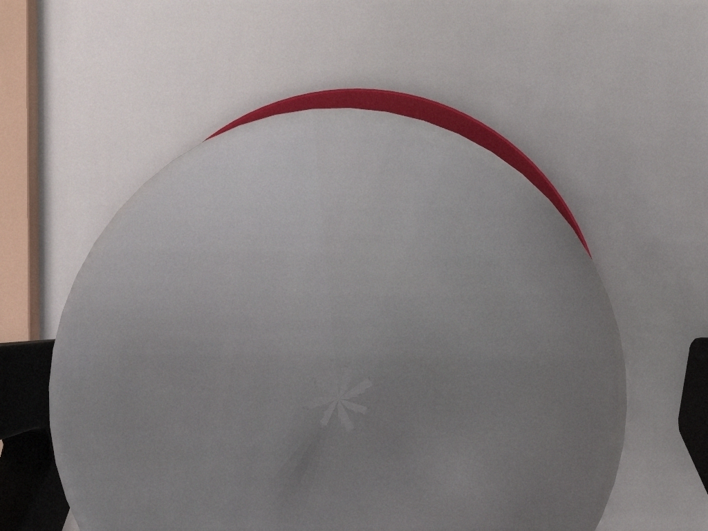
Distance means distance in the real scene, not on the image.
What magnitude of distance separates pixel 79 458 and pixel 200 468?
0.49 inches

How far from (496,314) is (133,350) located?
0.038 m

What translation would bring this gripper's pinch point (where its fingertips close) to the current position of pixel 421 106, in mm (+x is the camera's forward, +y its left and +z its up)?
(29, -7, 46)

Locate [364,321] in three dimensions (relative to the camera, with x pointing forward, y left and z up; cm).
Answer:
(7.1, -0.1, -0.6)

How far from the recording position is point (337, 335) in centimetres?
7.1

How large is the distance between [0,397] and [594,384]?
0.062 m

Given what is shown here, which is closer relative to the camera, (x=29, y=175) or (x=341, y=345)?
(x=341, y=345)

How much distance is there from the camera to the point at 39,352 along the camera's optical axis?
0.261ft

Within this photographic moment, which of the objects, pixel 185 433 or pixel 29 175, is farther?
pixel 29 175

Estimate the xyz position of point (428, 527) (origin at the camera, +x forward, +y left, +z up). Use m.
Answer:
(0.071, -0.008, -0.027)

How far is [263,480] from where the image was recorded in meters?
0.071

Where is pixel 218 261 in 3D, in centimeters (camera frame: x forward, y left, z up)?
(7.1, 1.4, 0.0)

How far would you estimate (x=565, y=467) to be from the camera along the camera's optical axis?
0.071m

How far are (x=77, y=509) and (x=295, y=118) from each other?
4.6cm

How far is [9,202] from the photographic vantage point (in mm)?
123

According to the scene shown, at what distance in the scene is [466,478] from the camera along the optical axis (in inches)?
2.79

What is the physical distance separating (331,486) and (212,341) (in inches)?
0.76

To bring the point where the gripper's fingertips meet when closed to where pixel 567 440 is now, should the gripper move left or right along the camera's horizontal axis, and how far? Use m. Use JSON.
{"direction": "right", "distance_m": 0.017}

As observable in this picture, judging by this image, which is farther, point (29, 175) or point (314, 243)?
point (29, 175)

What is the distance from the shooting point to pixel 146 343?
71 millimetres

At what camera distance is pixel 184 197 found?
7.1 cm

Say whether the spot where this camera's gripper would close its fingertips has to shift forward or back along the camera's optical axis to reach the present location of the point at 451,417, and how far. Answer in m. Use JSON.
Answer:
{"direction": "back", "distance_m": 0.026}

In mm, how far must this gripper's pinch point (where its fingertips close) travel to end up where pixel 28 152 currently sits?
78

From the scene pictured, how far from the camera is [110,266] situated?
0.071 meters
